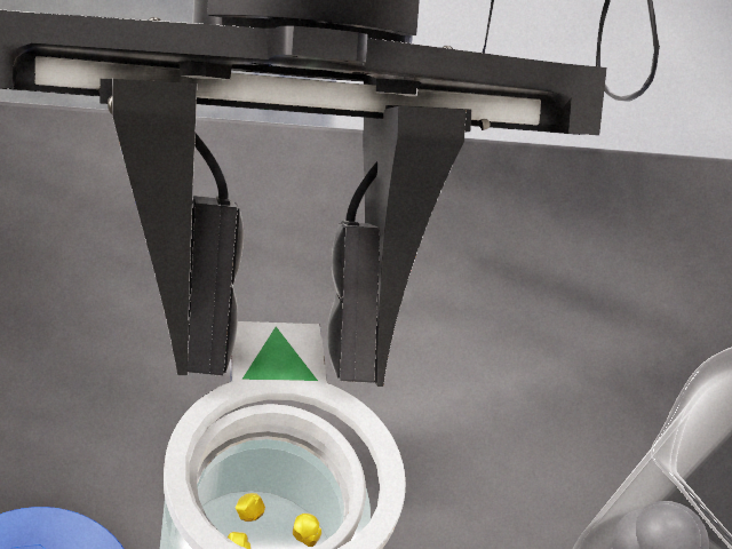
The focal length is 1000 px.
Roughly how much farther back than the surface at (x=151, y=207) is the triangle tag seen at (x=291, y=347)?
approx. 38 millimeters
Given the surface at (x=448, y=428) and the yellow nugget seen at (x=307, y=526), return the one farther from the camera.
the surface at (x=448, y=428)
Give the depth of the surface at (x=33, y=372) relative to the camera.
approx. 328 millimeters
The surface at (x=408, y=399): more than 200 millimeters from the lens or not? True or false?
true
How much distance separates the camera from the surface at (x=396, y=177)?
approx. 254 millimeters
